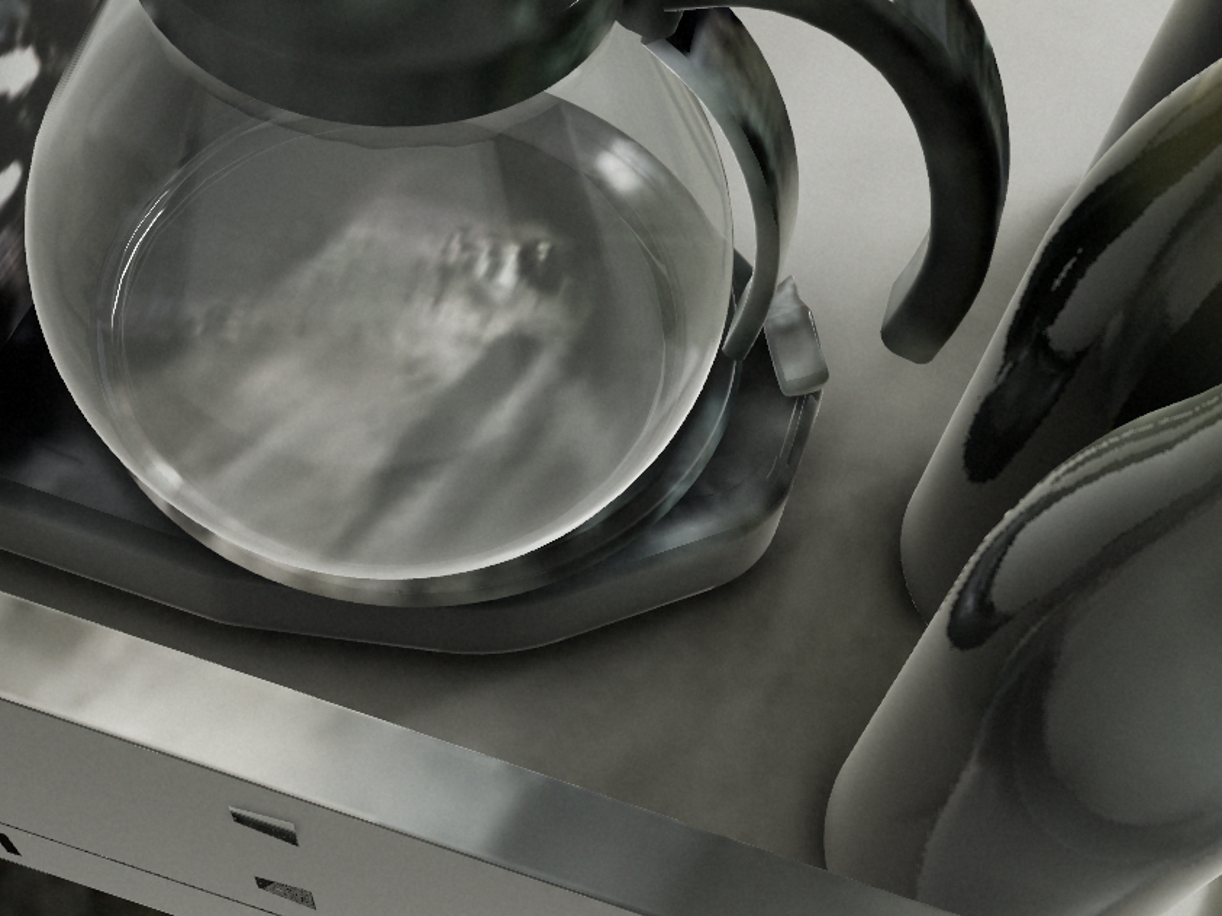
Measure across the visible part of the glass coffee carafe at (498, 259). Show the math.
Real span ≈ 19.6 cm
Endpoints: (26, 259), (991, 259)
Apparent span = 991 - 26 = 965 px
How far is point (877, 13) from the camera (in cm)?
30.5
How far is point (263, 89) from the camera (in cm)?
27.9
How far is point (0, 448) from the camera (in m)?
0.384
